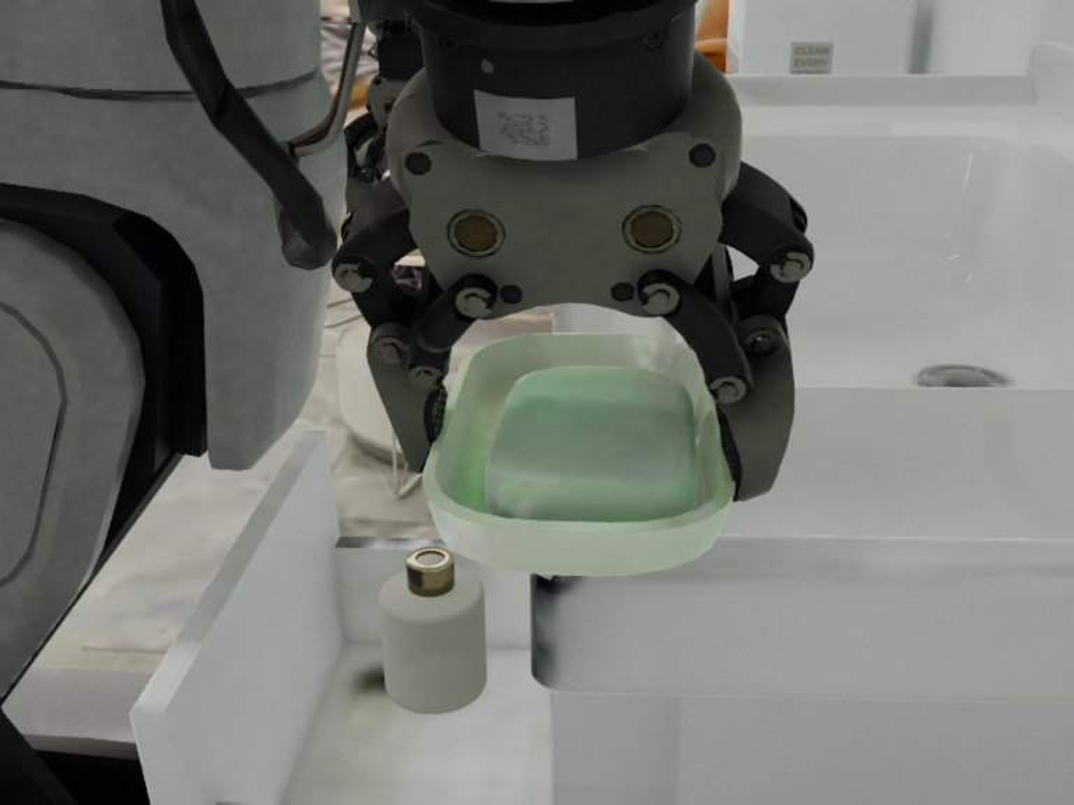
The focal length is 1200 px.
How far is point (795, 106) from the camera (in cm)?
125.5
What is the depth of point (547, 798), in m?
0.682
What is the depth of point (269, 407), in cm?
59.1
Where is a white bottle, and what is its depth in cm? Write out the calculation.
Pixel: (437, 639)
Opposite edges: (431, 596), (439, 714)
Apparent size = √((439 - 431)² + (714 - 596)²) = 118 px
Real size ≈ 7.7 cm
Distance = focal length × real size / apparent size = 1200 × 7.7 / 118 = 78.3 cm
